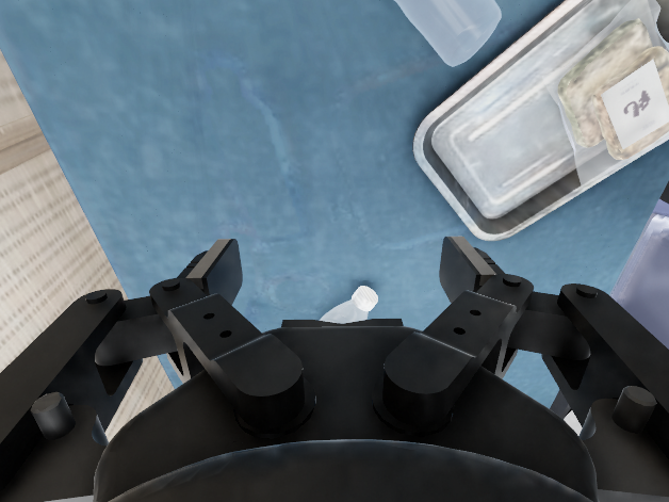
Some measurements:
closer one (the spot at [84, 392], the clear bottle at [430, 5]) ... spot at [84, 392]
the food package at [622, 74] depth beyond the spot at [80, 298] (millimeters) ... 209
camera range to the spot at [219, 427] (millimeters) ... 60
the food package at [622, 74] ↔ the spot at [219, 427] distance (millimeters) ... 411
farther of the spot at [55, 94] and the spot at [22, 451] ... spot at [55, 94]
distance from camera to the spot at [104, 84] (millimeters) ... 358
depth to the spot at [124, 258] (millimeters) ... 473
